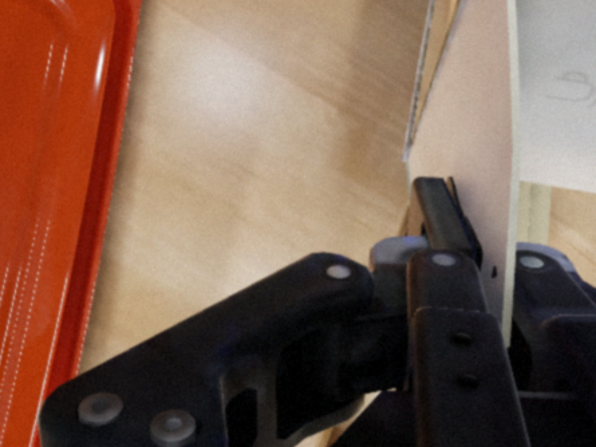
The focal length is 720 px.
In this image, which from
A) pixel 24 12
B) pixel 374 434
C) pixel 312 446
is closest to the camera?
pixel 374 434

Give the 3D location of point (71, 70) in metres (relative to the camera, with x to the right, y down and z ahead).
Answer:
(-0.084, -0.057, 0.264)

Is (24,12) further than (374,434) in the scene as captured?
Yes

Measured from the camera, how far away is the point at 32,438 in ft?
0.78

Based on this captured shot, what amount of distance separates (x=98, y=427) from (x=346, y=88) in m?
0.26

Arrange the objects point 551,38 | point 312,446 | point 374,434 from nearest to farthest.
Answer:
1. point 374,434
2. point 551,38
3. point 312,446

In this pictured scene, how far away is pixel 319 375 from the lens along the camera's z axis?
123mm

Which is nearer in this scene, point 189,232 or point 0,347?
point 0,347

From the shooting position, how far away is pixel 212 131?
11.58 inches

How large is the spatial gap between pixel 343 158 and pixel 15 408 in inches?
6.45

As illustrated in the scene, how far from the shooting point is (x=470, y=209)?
14.3 centimetres

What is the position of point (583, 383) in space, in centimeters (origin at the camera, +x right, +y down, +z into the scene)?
(3.6, 2.0, 9.3)

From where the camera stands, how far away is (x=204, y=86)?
29.6 cm

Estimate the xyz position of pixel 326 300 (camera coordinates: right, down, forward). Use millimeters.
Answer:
(4, 12, 113)

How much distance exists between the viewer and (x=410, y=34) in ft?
1.12

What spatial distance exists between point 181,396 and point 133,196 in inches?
7.72

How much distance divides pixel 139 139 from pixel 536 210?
180 millimetres

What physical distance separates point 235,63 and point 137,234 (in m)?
0.09

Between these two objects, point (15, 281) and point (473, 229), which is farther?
point (15, 281)

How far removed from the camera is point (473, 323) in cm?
10.0

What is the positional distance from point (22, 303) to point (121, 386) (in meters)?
0.17

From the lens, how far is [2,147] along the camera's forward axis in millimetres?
248

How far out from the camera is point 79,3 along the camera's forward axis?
26.9 cm
